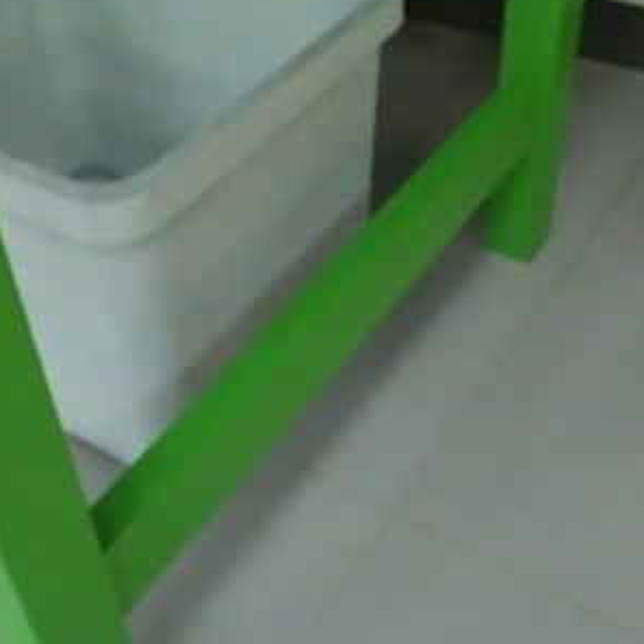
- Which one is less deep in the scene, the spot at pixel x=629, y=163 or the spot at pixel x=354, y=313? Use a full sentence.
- Depth-wise, of the spot at pixel x=629, y=163 and the spot at pixel x=354, y=313, the nearer is the spot at pixel x=354, y=313.
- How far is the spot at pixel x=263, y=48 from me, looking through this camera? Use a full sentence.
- From the viewpoint of this photo, the spot at pixel x=263, y=48 is 879 millimetres away.
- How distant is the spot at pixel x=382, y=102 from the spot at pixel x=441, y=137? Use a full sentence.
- The real-world distance between the spot at pixel x=441, y=137 and the spot at pixel x=382, y=102 is approximately 104 millimetres.
